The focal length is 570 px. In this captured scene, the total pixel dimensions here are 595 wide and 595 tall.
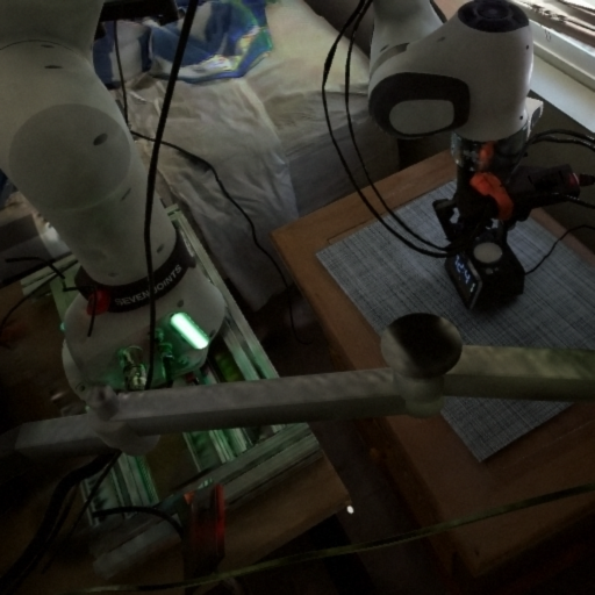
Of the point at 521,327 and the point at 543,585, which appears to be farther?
the point at 543,585

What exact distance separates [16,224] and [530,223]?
38.40 inches

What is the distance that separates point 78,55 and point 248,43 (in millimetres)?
1010

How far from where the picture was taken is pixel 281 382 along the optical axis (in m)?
0.328

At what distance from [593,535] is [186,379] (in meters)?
0.895

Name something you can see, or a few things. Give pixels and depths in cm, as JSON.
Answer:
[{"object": "small black box", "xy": [487, 265], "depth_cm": 82.6}]

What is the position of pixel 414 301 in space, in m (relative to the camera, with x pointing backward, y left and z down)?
(-0.895, -0.184, 0.006)

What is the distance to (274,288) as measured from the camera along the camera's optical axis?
1.365 m

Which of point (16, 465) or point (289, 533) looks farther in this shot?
point (289, 533)

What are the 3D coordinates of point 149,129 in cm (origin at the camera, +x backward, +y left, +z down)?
(-129.1, 33.6, -38.1)

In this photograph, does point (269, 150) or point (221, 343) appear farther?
point (269, 150)

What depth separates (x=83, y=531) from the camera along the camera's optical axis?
668 mm

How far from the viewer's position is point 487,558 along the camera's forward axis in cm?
65.8

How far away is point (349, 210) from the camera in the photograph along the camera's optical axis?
1047 mm

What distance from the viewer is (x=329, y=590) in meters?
1.252

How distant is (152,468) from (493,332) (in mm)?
509

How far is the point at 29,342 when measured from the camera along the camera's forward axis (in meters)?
0.868

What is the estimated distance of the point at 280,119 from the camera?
1219 mm
